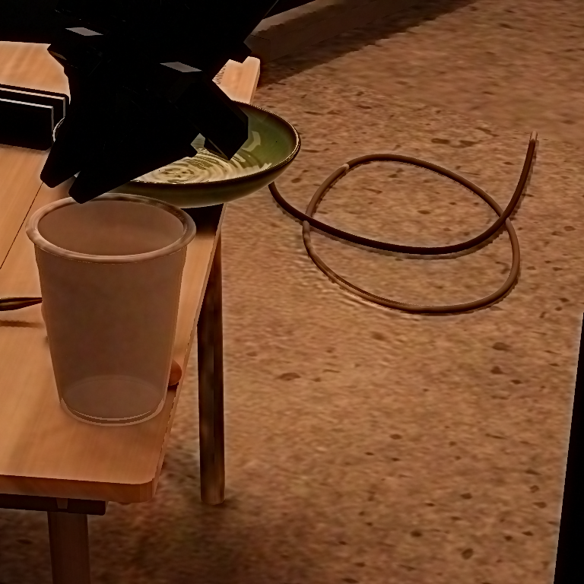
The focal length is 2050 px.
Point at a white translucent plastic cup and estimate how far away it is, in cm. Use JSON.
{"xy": [98, 318], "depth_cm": 123.7}
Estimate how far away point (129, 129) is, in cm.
125.6
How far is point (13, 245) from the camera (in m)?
1.526
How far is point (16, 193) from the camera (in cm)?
161.7
